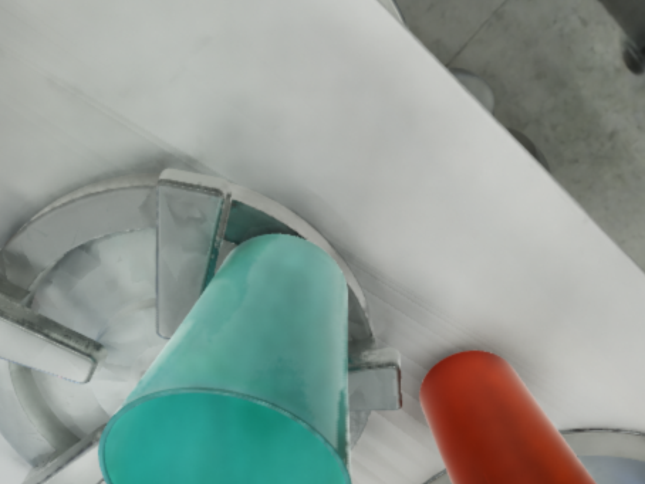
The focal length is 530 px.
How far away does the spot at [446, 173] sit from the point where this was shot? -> Its depth is about 15.8 centimetres.
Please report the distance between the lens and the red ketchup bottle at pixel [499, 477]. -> About 13.2 centimetres from the camera.
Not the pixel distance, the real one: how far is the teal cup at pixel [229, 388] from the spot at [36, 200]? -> It's about 10.6 centimetres.
